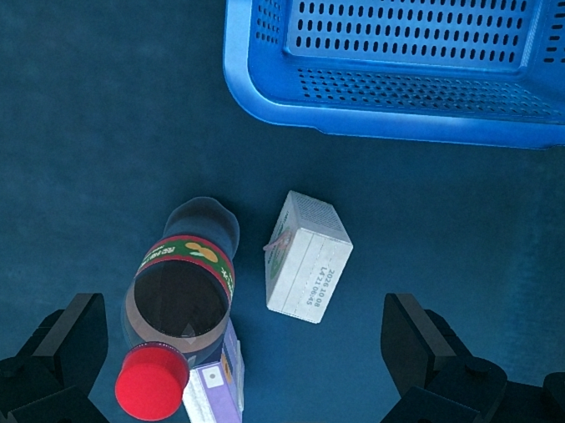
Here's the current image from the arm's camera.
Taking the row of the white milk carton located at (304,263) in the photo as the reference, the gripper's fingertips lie below it.
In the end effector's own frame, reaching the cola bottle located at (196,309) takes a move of 1 inch to the left, 2 inches down and 4 inches forward.
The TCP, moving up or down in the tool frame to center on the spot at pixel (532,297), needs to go 5 inches down.
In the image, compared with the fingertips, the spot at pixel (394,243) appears higher.
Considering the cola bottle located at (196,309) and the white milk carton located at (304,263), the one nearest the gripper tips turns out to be the cola bottle.
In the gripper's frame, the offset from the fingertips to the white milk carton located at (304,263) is 2 inches to the right, 2 inches down and 7 inches forward.
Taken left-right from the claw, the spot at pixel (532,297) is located 10 inches to the right.
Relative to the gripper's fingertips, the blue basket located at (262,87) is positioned 0 inches to the right, 2 inches up and 7 inches forward.
